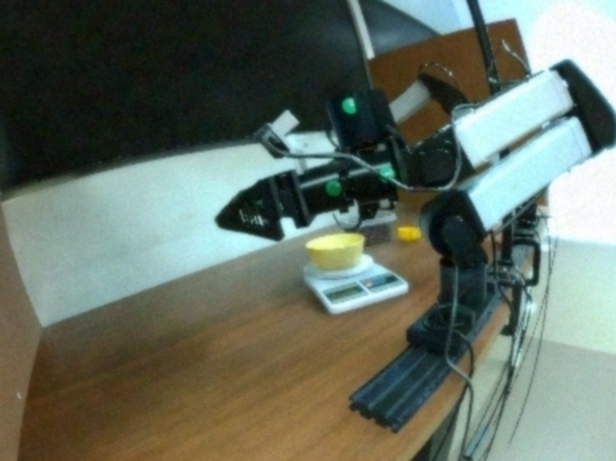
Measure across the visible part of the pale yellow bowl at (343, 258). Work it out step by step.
True size ≈ 10.2 cm
Opposite edges: (310, 256), (362, 249)
Size in the image = √((362 − 310)² + (256 − 249)²) = 52 px
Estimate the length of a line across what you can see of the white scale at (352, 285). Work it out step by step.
True size ≈ 16.8 cm
Opposite edges: (310, 289), (399, 277)
Size in the image = √((399 − 310)² + (289 − 277)²) = 90 px
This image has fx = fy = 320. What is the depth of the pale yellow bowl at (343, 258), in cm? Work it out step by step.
Depth = focal length × true size / size in the image = 320 × 10.2 / 52 = 62.8 cm
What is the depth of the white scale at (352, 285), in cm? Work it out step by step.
Depth = focal length × true size / size in the image = 320 × 16.8 / 90 = 59.7 cm
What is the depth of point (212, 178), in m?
0.956
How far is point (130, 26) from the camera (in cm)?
76.0
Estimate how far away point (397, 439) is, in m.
0.236
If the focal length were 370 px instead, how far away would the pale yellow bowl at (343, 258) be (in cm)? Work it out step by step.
Depth = focal length × true size / size in the image = 370 × 10.2 / 52 = 72.6 cm
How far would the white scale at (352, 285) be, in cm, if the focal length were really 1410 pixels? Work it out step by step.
Depth = focal length × true size / size in the image = 1410 × 16.8 / 90 = 263.2 cm
